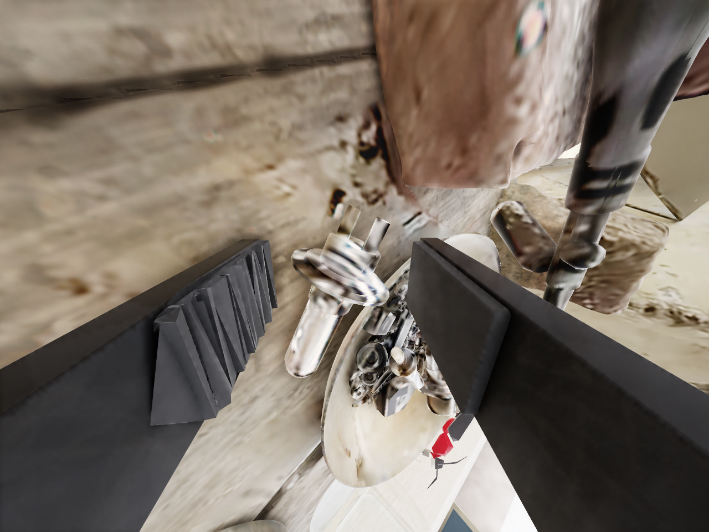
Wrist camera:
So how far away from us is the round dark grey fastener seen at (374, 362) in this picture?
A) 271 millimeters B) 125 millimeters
B
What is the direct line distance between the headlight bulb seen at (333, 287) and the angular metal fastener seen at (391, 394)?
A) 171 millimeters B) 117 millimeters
B
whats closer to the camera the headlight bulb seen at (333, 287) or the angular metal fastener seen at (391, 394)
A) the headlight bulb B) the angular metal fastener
A
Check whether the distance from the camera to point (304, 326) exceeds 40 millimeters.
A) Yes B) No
A
